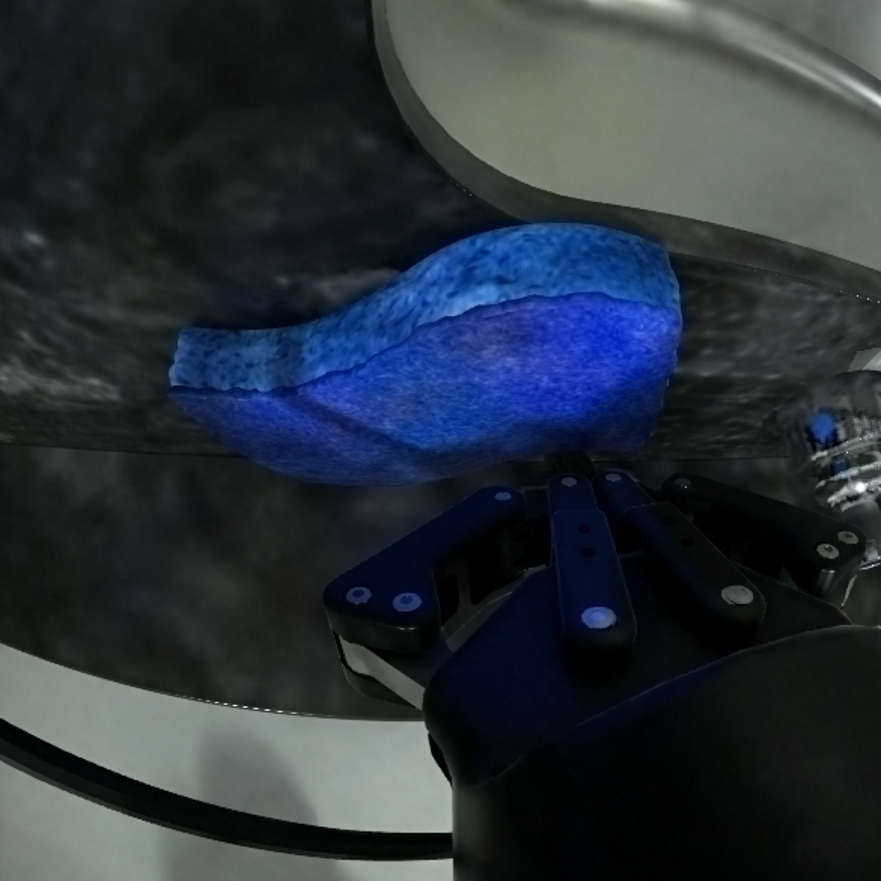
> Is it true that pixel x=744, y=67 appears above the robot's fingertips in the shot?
yes
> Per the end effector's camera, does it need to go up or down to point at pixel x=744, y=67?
up
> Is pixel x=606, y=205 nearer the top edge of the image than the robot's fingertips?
yes
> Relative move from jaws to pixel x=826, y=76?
right by 13.8 cm, up by 17.9 cm, forward by 2.6 cm
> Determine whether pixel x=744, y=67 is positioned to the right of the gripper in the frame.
yes
